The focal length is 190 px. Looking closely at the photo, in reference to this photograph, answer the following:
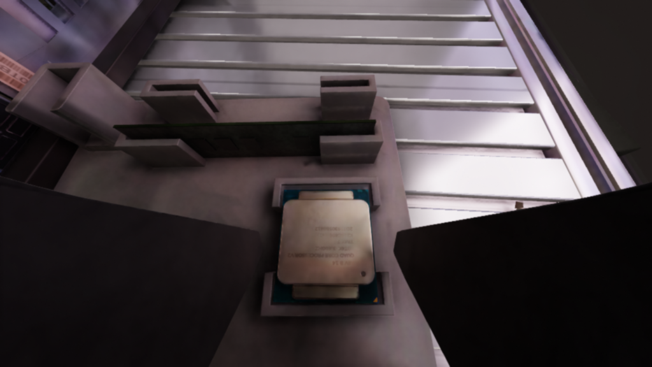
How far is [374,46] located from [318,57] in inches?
2.15

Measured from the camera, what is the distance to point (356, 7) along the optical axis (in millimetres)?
206

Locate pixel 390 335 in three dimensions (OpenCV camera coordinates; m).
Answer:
(0.029, 0.069, 0.086)

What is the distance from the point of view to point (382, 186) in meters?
0.114

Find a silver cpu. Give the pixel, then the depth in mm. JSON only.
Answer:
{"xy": [338, 234], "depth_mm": 88}

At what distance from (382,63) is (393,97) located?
42 mm

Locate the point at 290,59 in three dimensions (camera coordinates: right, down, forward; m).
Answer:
(-0.033, -0.114, 0.174)

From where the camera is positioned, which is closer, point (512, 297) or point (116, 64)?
point (512, 297)

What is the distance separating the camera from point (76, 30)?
0.138 m

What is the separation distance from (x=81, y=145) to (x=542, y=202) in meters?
0.305

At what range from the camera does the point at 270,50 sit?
0.589ft

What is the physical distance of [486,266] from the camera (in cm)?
3.8

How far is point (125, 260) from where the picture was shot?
1.13 inches

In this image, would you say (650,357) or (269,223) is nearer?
(650,357)

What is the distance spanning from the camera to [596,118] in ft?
2.389

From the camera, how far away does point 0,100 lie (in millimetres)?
107
